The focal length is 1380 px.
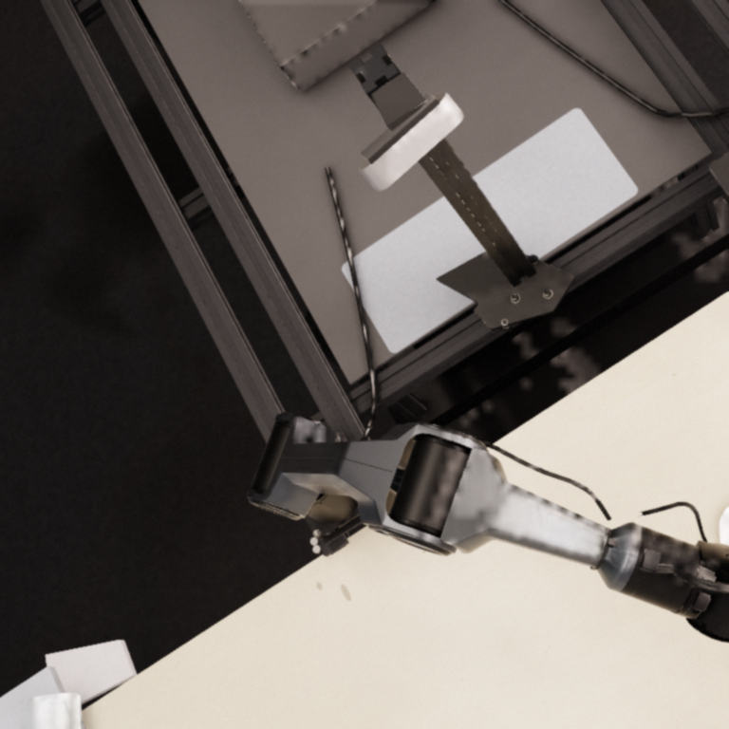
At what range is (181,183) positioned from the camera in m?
2.598

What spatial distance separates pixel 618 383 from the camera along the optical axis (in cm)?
145.3

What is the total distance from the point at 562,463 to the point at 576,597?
140 mm

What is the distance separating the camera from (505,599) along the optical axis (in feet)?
4.706

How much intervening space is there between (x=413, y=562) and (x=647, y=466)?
26.9 centimetres

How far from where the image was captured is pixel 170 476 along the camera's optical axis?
8.034ft

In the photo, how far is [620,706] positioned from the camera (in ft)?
4.492

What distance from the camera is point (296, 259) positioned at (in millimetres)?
1634

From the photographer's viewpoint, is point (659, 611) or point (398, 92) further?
point (659, 611)

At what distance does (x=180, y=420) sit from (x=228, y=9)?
914 millimetres

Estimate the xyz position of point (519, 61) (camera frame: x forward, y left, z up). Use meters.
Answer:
(1.607, -0.181, 0.354)

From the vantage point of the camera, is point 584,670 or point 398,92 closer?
point 398,92

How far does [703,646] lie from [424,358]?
439 mm

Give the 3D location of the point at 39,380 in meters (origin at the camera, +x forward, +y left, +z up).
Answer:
(2.592, 0.612, -0.029)

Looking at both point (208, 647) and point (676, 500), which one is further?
point (208, 647)

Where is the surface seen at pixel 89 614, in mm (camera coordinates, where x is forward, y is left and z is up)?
(2432, 485, -442)

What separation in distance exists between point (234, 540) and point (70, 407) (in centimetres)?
43.0

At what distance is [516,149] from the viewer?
5.181ft

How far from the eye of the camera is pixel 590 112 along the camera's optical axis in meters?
1.562

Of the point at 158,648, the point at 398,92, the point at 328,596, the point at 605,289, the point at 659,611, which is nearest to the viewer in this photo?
the point at 398,92

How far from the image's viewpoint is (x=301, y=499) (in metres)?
1.332

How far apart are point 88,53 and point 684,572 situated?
1089 mm

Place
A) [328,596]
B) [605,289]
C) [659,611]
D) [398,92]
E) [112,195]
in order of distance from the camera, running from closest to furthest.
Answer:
[398,92] < [659,611] < [328,596] < [605,289] < [112,195]
